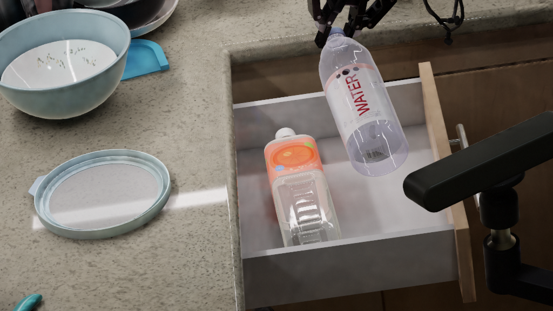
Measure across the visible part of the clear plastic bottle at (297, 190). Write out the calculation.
Physical size ≈ 8.0 cm
Endpoints: (272, 197), (327, 184)
Apparent size = sqrt((327 - 272)^2 + (197 - 184)^2) = 57 px
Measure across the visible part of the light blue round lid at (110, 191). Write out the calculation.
Physical size ≈ 18.9 cm
Endpoints: (37, 216), (168, 172)
Apparent size = sqrt((168 - 37)^2 + (216 - 172)^2) = 138 px
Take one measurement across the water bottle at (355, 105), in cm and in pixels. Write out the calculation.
Physical size ≈ 8.0 cm
Endpoints: (332, 114), (387, 93)
Apparent size = sqrt((387 - 332)^2 + (114 - 93)^2) = 59 px
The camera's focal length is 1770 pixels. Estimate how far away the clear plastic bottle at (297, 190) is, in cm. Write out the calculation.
Depth = focal length * physical size / apparent size = 1770 * 8.0 / 57 = 248.4 cm
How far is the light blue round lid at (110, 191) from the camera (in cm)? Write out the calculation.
Depth = focal length * physical size / apparent size = 1770 * 18.9 / 138 = 242.4 cm
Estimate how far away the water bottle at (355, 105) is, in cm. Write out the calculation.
Depth = focal length * physical size / apparent size = 1770 * 8.0 / 59 = 240.0 cm
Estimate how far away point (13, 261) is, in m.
2.34
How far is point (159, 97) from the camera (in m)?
2.62
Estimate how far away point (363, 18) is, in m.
2.52
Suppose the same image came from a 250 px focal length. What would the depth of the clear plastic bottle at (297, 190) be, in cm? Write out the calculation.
Depth = focal length * physical size / apparent size = 250 * 8.0 / 57 = 35.1 cm
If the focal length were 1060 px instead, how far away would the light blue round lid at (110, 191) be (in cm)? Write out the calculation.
Depth = focal length * physical size / apparent size = 1060 * 18.9 / 138 = 145.2 cm
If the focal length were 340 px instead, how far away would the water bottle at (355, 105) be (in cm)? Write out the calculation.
Depth = focal length * physical size / apparent size = 340 * 8.0 / 59 = 46.1 cm
